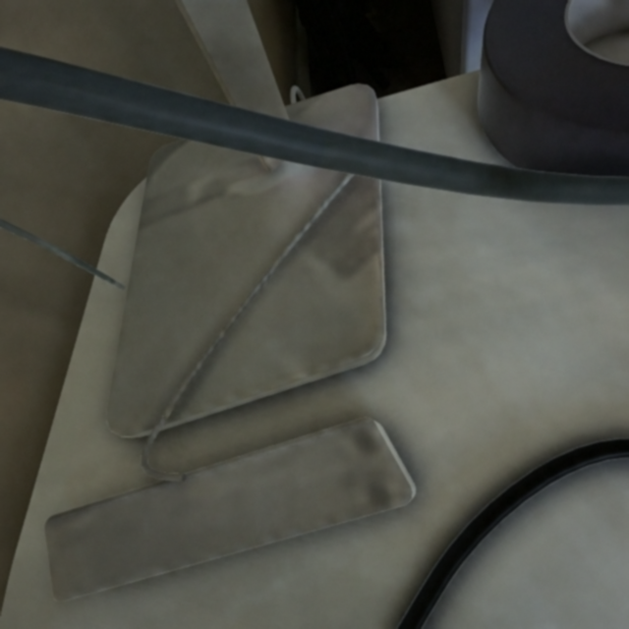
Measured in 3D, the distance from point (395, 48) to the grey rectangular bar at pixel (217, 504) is 158.0 centimeters.
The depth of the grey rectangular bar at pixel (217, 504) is 17.3 centimeters.
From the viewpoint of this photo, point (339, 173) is 23.5 centimeters away.
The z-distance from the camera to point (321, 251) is 21.9 centimeters.
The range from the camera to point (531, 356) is 18.0 centimeters.
